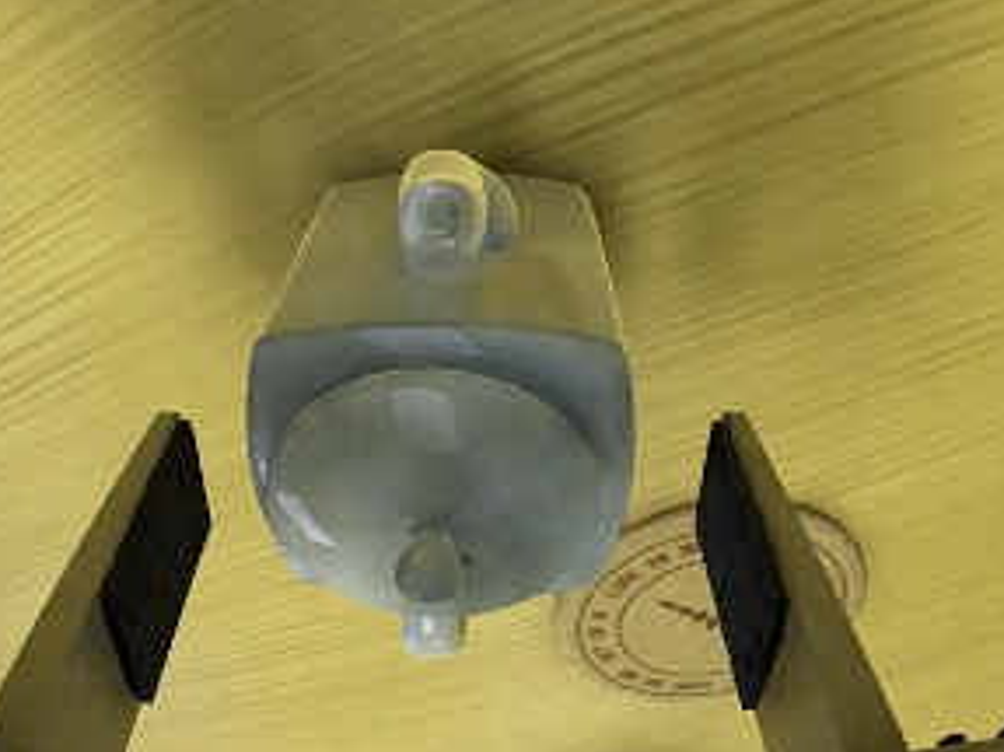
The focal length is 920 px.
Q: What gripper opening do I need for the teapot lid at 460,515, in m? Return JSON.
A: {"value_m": 0.054}
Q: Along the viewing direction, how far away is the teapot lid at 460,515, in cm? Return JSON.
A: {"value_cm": 14.2}
